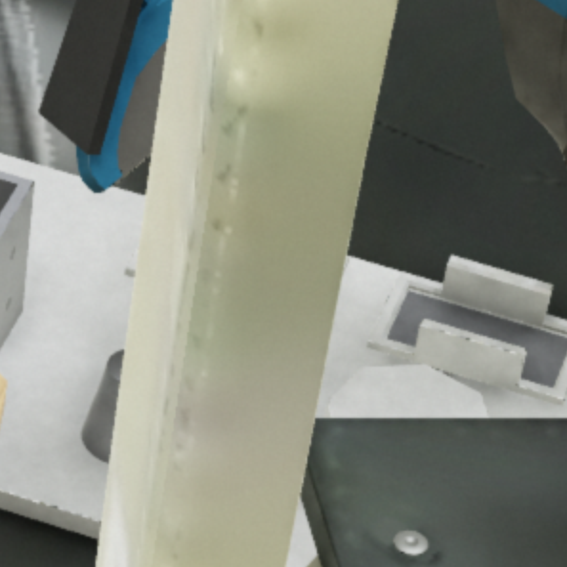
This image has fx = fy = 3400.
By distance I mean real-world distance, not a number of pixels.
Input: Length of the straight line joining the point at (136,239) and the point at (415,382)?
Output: 12.2 cm
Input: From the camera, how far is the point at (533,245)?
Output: 100.8 cm
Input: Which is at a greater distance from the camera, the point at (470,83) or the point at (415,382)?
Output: the point at (470,83)
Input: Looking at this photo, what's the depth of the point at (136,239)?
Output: 97.5 cm
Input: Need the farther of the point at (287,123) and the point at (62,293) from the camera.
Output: the point at (62,293)
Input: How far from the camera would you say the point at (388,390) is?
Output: 88.5 cm
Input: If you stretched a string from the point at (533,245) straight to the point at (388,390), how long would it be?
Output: 13.8 cm
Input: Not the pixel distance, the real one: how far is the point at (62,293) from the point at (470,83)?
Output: 17.6 cm
